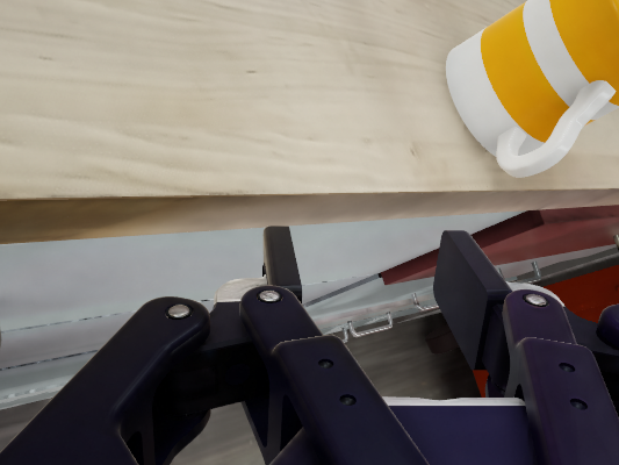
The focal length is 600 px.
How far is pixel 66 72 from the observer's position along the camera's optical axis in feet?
0.56

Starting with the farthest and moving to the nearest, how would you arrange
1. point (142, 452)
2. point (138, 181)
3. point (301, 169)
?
1. point (301, 169)
2. point (138, 181)
3. point (142, 452)

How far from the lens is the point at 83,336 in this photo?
15.70 inches

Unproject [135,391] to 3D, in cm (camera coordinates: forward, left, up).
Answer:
(9.5, 2.8, -2.5)

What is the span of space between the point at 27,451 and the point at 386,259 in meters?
0.39

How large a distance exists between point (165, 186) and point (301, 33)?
10.6 centimetres

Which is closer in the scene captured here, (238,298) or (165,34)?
(238,298)

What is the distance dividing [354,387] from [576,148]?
0.36m

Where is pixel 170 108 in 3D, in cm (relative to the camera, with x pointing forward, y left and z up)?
(19.1, 4.5, 4.0)

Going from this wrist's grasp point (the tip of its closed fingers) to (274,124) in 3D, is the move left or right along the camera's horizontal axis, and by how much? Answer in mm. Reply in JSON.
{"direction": "left", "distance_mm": 28}

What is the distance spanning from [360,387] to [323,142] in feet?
0.51

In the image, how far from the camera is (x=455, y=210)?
13.02 inches

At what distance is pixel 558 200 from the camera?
0.40m

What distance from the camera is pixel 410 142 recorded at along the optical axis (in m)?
0.27

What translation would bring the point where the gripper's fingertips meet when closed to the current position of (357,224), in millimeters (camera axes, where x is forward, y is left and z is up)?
(132, -9, 10)

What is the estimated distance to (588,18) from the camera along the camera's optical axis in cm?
26.4

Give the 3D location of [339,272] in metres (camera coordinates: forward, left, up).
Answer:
(0.450, -0.022, -0.030)

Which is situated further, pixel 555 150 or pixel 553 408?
pixel 555 150

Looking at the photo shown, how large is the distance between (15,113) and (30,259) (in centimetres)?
6.9

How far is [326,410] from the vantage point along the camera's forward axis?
86 mm

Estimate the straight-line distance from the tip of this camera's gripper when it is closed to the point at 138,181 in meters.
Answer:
0.07

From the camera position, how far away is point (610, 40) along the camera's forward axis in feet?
0.86

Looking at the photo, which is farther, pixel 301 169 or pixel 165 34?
pixel 301 169

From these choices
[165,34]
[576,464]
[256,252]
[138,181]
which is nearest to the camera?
[576,464]

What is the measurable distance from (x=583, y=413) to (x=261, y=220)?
0.16m

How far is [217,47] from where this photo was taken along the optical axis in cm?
21.5

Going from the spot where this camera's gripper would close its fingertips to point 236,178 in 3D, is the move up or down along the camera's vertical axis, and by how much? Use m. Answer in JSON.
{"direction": "up", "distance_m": 0.025}
